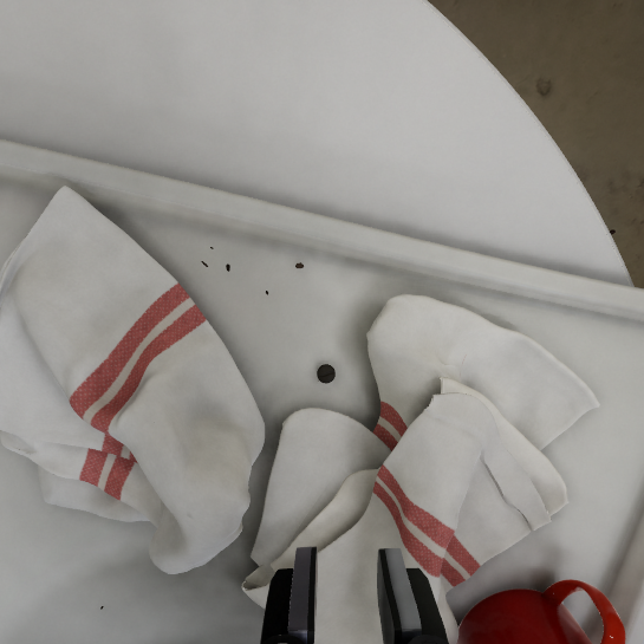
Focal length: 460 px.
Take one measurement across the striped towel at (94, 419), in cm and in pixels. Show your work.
True span ≈ 12.9 cm
Edges: (39, 480), (198, 309)
Span in pixels = √((198 - 39)² + (480 - 309)²) = 233 px
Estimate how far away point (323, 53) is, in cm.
23.8
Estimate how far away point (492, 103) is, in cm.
24.4
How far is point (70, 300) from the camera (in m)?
0.218
